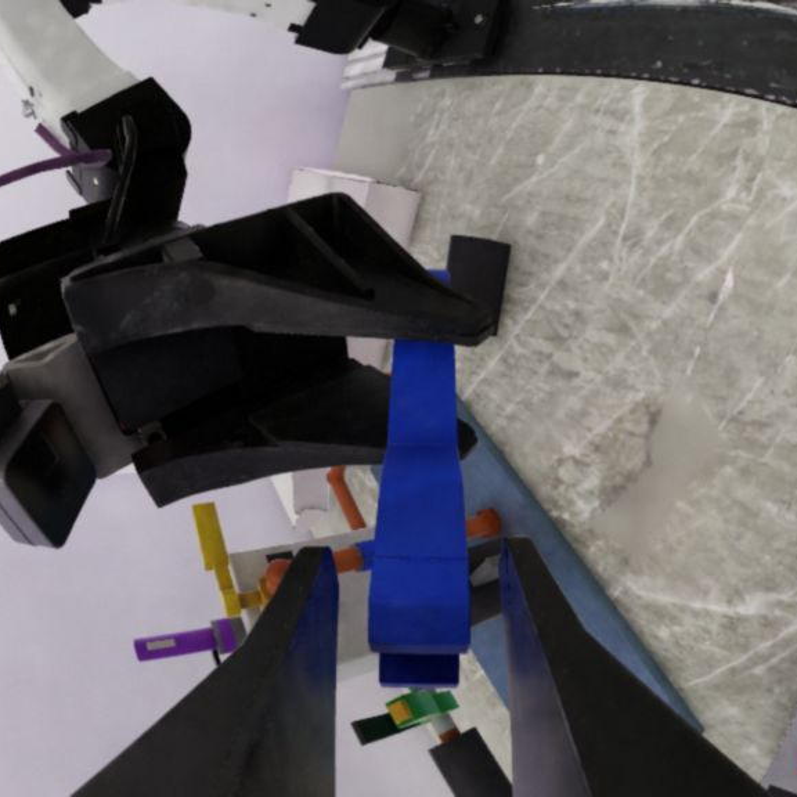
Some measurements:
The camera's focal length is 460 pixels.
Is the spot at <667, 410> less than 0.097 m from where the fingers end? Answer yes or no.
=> No
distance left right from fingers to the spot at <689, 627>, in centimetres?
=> Right 16.4 cm
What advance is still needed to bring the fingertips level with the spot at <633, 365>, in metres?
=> 0.195 m
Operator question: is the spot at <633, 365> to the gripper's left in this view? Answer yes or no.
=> No
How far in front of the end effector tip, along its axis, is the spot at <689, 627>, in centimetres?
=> 11.0 cm
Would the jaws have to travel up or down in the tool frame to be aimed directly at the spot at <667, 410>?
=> Down
